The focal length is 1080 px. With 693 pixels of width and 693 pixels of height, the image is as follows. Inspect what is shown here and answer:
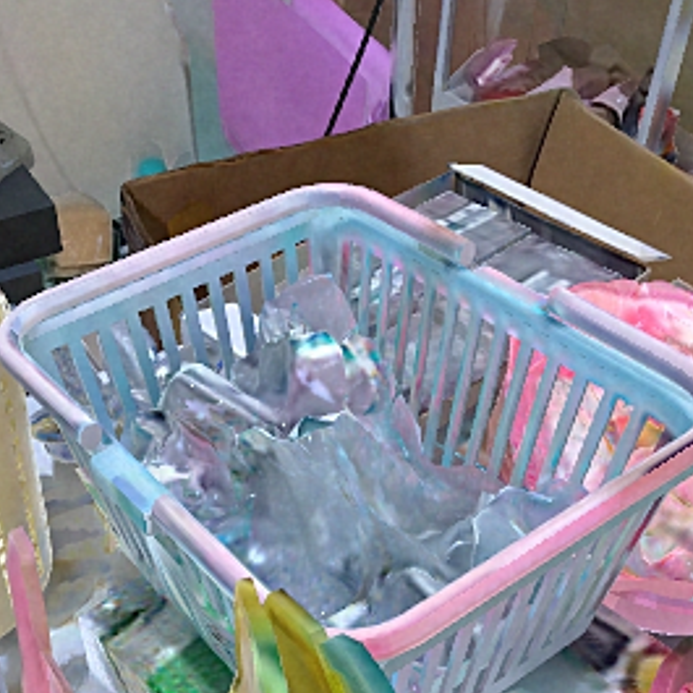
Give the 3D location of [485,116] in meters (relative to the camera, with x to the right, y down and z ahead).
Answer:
(0.115, -0.191, 0.966)

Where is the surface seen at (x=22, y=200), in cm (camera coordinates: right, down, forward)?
(-15.3, -6.8, 51.1)

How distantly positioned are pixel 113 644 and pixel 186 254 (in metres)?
0.12

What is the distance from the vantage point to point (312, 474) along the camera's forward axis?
0.937 feet

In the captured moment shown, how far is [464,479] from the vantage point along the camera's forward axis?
31.9 centimetres

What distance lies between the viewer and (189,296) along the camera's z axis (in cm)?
32.9

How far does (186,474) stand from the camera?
1.001 ft

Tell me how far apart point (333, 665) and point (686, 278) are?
31.92 inches

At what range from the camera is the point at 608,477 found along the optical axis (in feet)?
0.95

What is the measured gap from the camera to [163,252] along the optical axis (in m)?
0.32

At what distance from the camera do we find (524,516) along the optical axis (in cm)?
29.4

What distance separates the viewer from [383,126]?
0.93m

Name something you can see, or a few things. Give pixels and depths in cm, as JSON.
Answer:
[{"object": "light blue pink basket", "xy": [299, 210], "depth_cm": 34.8}]
